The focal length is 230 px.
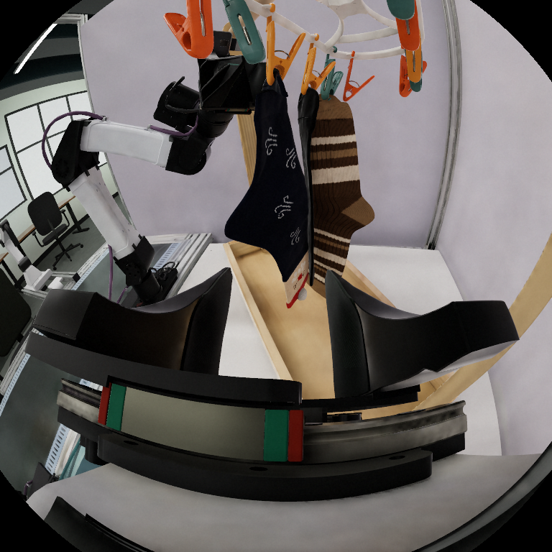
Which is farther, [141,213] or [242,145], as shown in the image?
[141,213]

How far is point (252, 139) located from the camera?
0.439 metres

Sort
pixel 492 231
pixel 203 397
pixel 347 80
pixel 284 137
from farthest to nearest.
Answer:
pixel 492 231
pixel 347 80
pixel 284 137
pixel 203 397

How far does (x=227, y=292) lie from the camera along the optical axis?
5.49 inches

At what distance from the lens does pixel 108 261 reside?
28.91 inches

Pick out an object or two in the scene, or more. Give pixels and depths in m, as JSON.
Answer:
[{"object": "navy sock", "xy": [277, 187], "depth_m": 0.196}, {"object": "black sock", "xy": [306, 109], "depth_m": 0.189}, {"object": "white clip hanger", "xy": [256, 51], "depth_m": 0.087}]

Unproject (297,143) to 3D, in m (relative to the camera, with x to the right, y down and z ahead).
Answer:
(0.055, -0.341, 0.530)

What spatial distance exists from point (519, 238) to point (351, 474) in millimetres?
482

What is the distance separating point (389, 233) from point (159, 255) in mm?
738

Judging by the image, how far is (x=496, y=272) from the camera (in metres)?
0.317

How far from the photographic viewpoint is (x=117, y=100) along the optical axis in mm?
461

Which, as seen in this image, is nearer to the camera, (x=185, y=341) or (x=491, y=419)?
(x=185, y=341)

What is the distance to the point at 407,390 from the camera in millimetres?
68

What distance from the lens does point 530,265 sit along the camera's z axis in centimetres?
21.8

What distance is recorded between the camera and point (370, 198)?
0.593m

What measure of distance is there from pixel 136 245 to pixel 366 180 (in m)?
0.591

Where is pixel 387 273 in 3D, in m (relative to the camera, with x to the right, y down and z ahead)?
(0.271, -0.006, 0.525)

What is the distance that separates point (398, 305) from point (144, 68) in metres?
0.916
